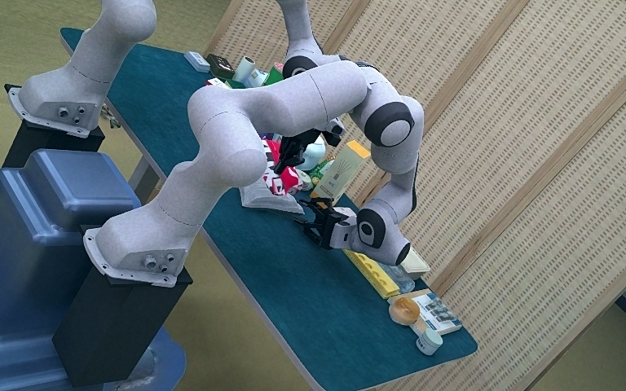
Need to know if the point at column 305, row 239 is further from the camera than the point at column 335, row 23. Reply YES or NO. -> NO
Camera distance of the long yellow box at column 375, row 271? -> 2.03 m
Which would the camera see as farther away: the point at column 401, row 77 or the point at column 567, row 159? -> the point at column 401, row 77
